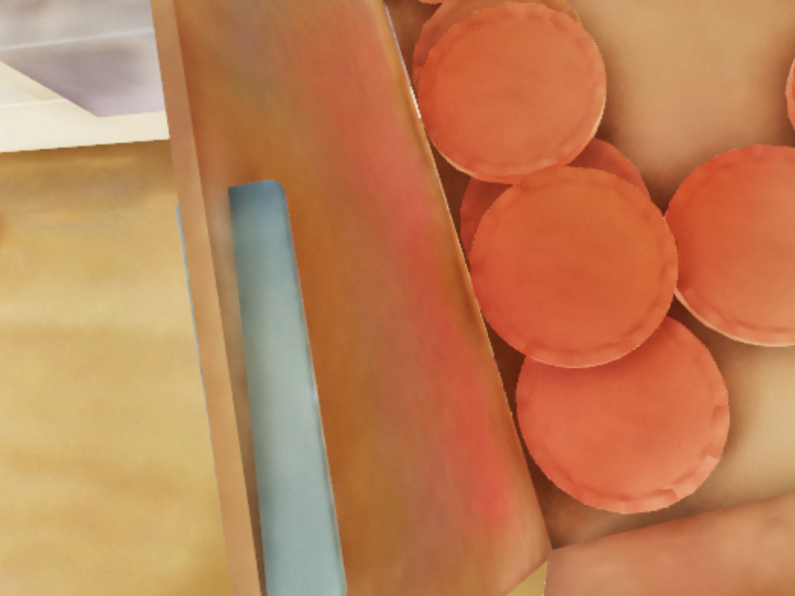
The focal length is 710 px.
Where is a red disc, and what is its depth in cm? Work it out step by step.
Location: (587, 259)
Opposite edges: (498, 197), (648, 336)
Size in the image = √((648 − 498)² + (336 − 197)²) = 205 px
Actual size ≈ 3.2 cm
Distance = focal length × actual size ÷ size in the image = 710 × 3.2 ÷ 205 = 11.1 cm
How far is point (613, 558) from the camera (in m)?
0.108
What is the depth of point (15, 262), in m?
0.372
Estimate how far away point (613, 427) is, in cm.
11.2
